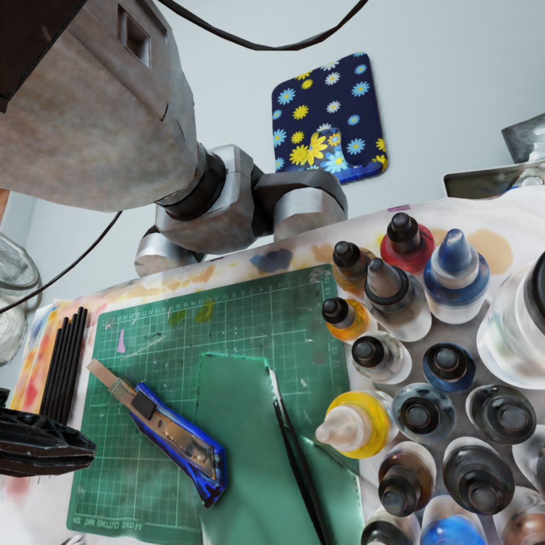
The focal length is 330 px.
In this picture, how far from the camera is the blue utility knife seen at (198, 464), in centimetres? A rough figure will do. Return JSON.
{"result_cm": 27}
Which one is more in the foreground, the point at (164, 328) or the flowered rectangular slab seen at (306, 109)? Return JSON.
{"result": "point at (164, 328)"}
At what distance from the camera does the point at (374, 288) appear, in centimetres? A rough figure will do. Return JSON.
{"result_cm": 15}
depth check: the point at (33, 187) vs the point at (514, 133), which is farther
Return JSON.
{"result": "point at (514, 133)"}
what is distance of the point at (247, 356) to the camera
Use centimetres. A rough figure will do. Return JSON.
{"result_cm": 30}
